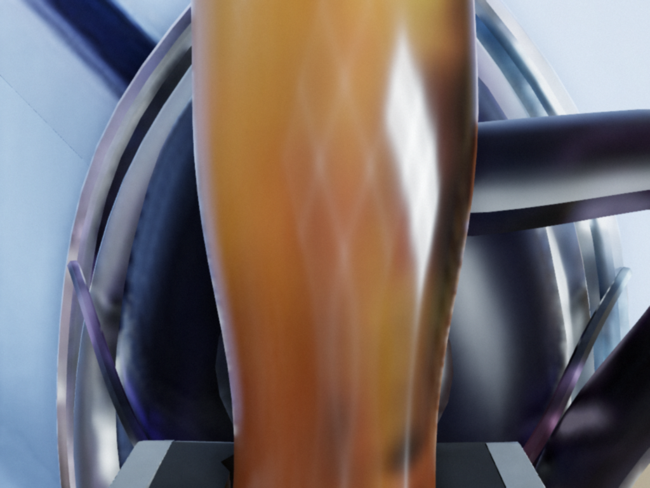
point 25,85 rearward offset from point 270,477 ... 11.9 cm
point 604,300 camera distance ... 14.2 cm
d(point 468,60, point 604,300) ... 9.9 cm
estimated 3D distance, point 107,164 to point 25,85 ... 5.5 cm
